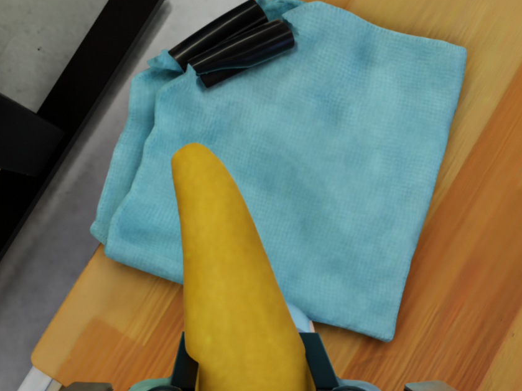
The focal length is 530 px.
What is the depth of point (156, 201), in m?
0.257
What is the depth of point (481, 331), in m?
0.262
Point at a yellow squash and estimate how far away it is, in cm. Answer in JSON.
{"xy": [251, 312], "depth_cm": 15.3}
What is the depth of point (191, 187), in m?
0.167
